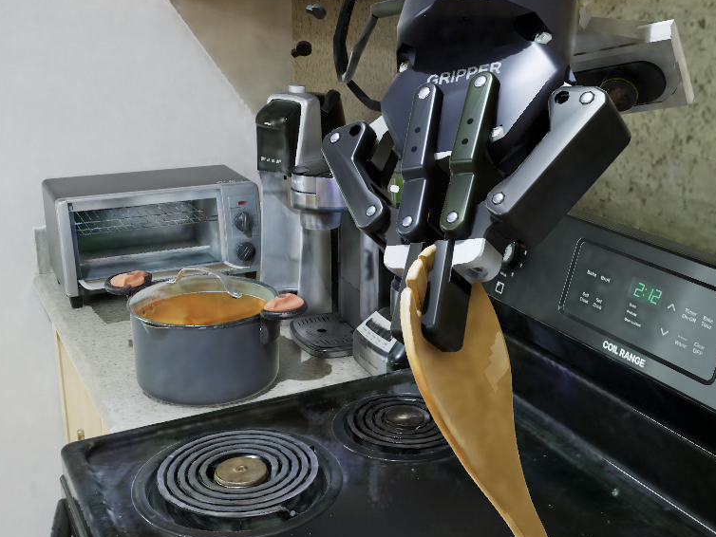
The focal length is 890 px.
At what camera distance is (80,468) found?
1.056 m

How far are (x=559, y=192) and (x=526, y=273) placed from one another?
0.835 meters

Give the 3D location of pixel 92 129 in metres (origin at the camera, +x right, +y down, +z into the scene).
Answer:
(-0.558, -0.293, 1.885)

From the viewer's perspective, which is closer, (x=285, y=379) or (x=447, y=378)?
(x=447, y=378)

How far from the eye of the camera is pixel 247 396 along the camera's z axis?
4.372 ft

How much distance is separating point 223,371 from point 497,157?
101.0 centimetres

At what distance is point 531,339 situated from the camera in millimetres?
1147

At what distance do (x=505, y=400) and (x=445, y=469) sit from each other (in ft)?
2.424

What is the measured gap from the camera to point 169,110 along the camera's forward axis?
1.947 meters

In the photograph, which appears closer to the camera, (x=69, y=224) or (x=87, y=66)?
(x=69, y=224)

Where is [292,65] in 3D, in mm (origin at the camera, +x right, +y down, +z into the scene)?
(-151, -467, 2046)

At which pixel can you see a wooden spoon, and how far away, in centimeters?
(457, 398), 33.3 centimeters

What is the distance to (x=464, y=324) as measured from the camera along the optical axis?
0.327 meters

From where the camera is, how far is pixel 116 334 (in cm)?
158.7

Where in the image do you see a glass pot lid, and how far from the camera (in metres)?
[206,304], 1.306 metres

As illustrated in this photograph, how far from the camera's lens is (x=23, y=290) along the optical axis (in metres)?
1.914

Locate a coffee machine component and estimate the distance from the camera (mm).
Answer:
[322, 327], 1566 mm

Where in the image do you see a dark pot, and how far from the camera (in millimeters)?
(252,351), 1315 millimeters

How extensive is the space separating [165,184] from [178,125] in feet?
0.786

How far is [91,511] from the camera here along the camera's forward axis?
0.972 m

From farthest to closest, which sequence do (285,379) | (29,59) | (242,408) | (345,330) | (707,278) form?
(29,59) → (345,330) → (285,379) → (242,408) → (707,278)
